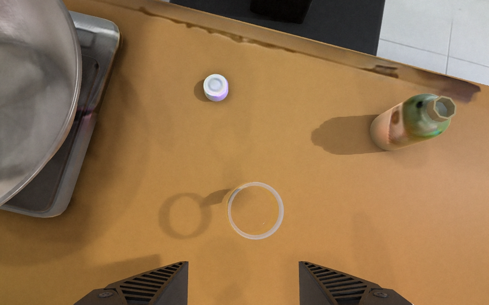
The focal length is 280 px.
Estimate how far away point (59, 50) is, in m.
0.232
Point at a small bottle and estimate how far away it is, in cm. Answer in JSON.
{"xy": [432, 114], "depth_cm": 20.7}
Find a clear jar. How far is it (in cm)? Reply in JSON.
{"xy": [257, 217], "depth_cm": 25.5}
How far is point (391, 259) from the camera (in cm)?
25.6
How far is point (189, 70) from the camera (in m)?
0.276
